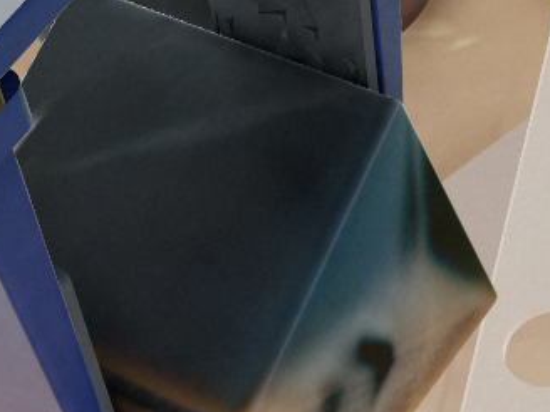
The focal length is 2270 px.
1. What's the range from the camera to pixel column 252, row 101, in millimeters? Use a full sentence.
The estimated depth of pixel column 252, row 101 from the camera is 290 mm.
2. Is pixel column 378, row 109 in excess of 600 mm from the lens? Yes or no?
no
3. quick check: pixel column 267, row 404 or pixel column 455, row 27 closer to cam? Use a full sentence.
Comparing pixel column 267, row 404 and pixel column 455, row 27, the smaller distance from the camera belongs to pixel column 267, row 404.
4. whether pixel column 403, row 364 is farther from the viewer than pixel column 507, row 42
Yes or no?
no
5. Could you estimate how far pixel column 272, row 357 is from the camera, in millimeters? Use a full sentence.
The estimated depth of pixel column 272, row 357 from the camera is 266 mm.
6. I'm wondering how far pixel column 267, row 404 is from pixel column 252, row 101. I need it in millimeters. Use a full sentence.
From pixel column 252, row 101 to pixel column 267, row 404 it is 45 mm.
